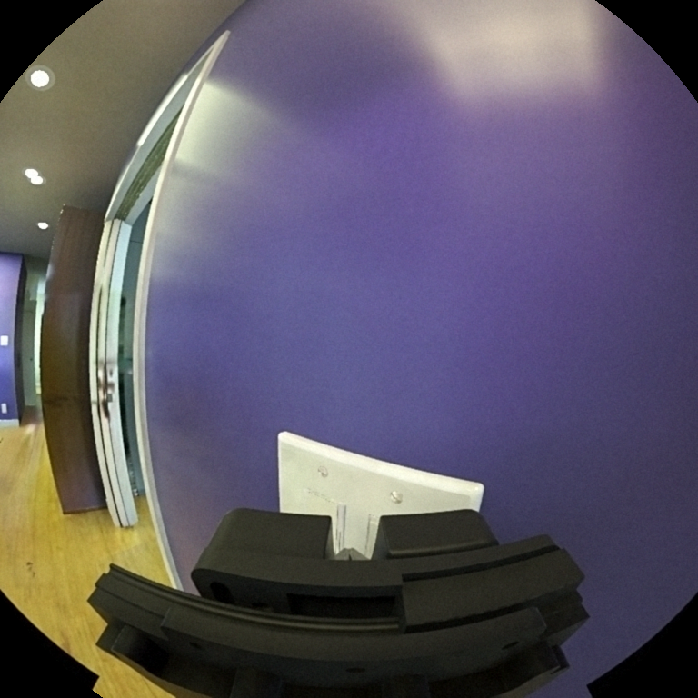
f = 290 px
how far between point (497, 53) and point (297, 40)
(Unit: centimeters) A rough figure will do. 26 cm
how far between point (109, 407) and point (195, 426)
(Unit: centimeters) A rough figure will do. 176 cm
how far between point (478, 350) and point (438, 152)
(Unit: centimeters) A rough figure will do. 10 cm
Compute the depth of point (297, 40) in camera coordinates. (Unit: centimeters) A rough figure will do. 20 cm
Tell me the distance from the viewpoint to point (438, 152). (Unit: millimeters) 121 mm
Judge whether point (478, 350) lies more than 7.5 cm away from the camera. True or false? true
